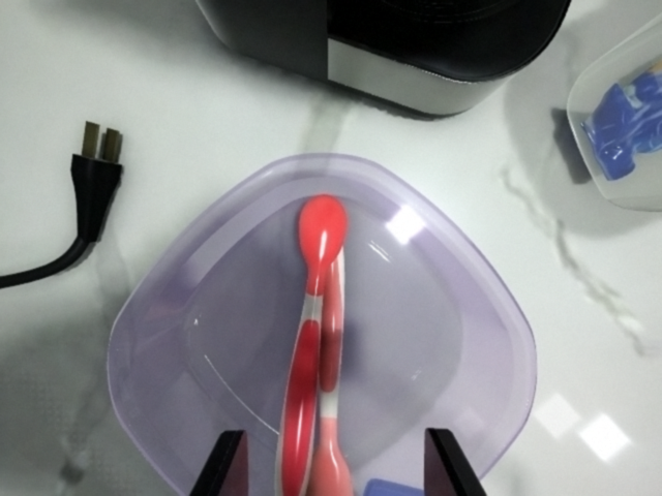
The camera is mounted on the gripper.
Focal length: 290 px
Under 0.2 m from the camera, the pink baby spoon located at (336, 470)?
Yes

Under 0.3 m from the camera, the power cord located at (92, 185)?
Yes

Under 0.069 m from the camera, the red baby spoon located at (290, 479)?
No

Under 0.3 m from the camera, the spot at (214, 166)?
Yes

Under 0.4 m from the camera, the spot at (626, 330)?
Yes

